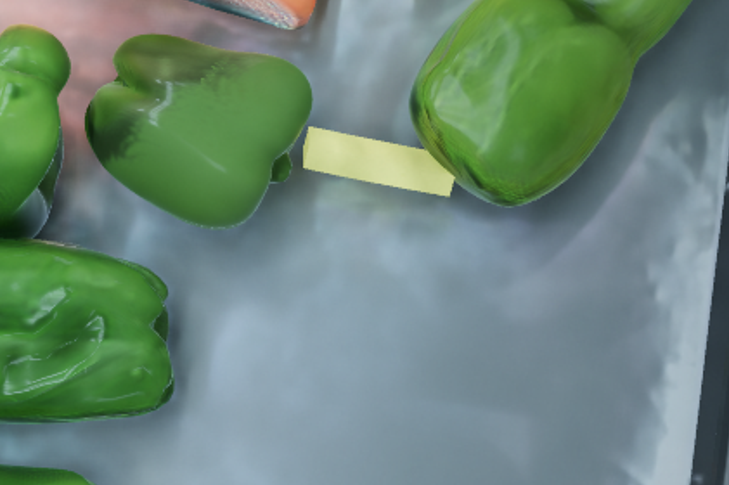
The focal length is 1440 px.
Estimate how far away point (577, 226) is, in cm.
62.3
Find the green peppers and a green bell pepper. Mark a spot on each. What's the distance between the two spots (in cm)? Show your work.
Green peppers: at (525, 84), depth ≈ 55.9 cm
Green bell pepper: at (208, 132), depth ≈ 54.6 cm
Difference in the image plane ≈ 12.5 cm
Depth difference = 55.9 - 54.6 = 1.3 cm
Straight-line distance = √(difference in the image plane² + depth difference²) = √(12.5² + 1.3²) = 12.6 cm
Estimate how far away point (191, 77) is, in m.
0.545
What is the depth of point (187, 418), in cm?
60.8
